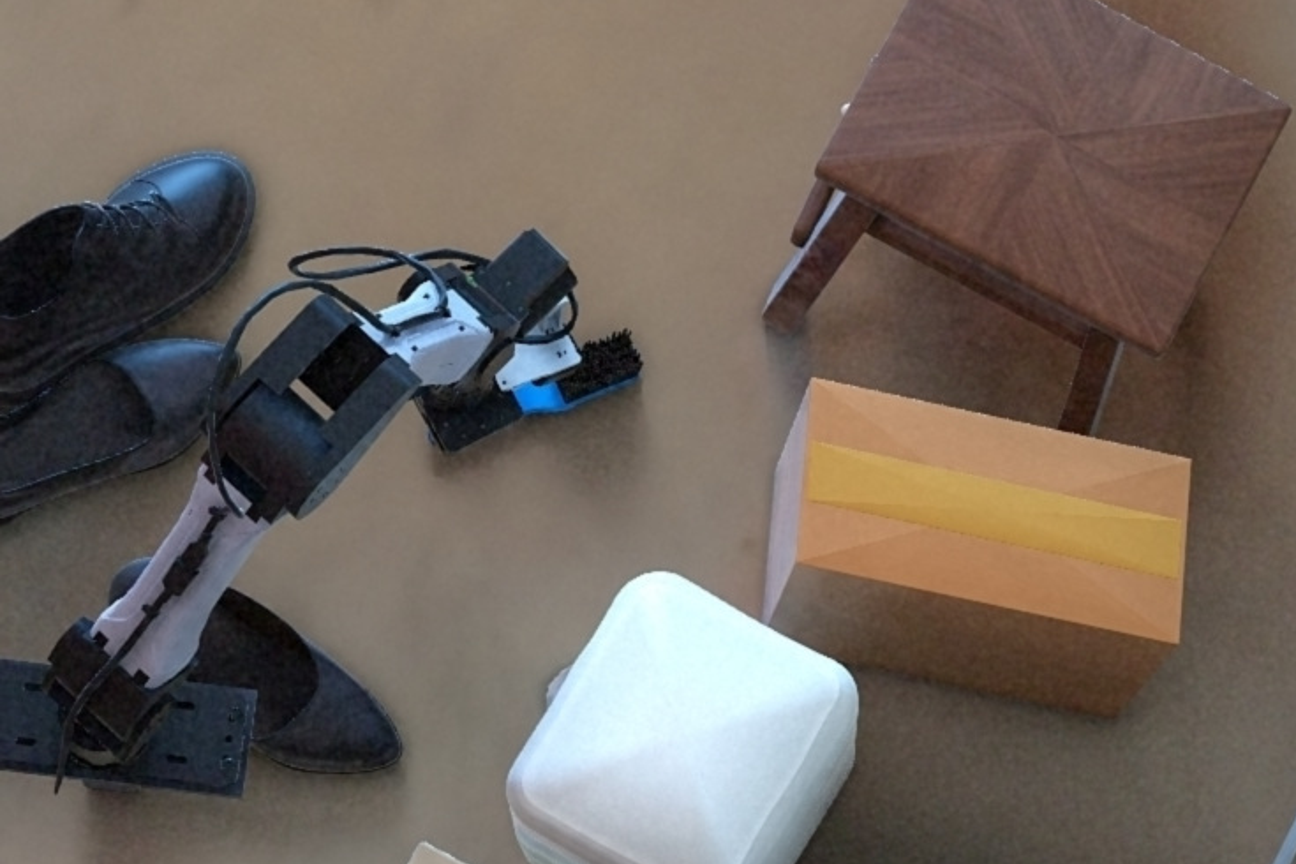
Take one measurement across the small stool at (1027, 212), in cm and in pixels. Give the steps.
Real span: about 29.1 cm
Edge pixels: (841, 114), (1191, 300)
Apparent span = sqrt((1191 - 841)^2 + (300 - 114)^2) = 396 px
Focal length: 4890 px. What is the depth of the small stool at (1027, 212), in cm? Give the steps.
Distance = focal length * real span / apparent span = 4890 * 29.1 / 396 = 359.3 cm
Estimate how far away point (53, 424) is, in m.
3.771
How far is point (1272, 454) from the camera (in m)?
3.898
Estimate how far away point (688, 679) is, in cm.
349.1
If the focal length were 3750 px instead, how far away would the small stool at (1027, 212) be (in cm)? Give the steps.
Distance = focal length * real span / apparent span = 3750 * 29.1 / 396 = 275.6 cm
